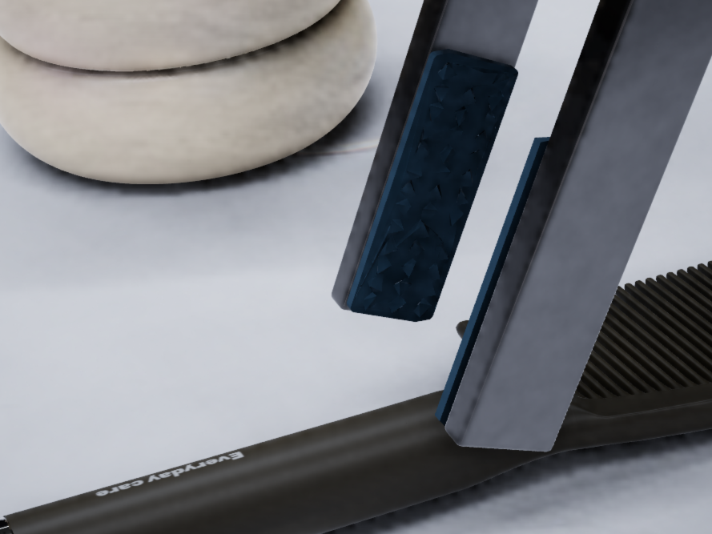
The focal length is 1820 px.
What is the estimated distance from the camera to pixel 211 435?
1.195 ft

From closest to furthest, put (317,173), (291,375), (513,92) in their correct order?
1. (291,375)
2. (317,173)
3. (513,92)

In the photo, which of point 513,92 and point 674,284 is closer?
point 674,284

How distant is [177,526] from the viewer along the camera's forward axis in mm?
312

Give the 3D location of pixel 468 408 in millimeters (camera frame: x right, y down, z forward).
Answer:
(19, 24, 303)

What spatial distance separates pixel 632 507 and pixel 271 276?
11.6 cm

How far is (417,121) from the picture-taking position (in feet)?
1.083

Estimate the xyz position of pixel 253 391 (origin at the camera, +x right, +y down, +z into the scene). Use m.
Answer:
(-0.021, 0.026, 0.376)

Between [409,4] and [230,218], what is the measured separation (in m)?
0.131

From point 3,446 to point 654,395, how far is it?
130mm

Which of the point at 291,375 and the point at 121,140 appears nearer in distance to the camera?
the point at 291,375

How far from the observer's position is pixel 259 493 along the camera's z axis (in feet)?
1.041

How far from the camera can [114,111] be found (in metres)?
0.438

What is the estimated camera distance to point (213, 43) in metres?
0.432

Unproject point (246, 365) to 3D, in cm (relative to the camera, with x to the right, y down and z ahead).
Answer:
(-2.3, 2.1, 38.4)

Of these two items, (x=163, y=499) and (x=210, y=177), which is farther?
(x=210, y=177)

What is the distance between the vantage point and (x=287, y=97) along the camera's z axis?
444 millimetres

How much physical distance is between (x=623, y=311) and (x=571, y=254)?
0.084m

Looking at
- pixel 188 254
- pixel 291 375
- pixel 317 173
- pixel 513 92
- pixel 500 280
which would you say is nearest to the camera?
pixel 500 280

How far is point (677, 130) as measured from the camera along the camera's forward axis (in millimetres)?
292

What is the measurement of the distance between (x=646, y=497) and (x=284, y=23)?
16.1cm

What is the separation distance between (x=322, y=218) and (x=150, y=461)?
0.320 feet

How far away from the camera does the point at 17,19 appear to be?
1.431ft
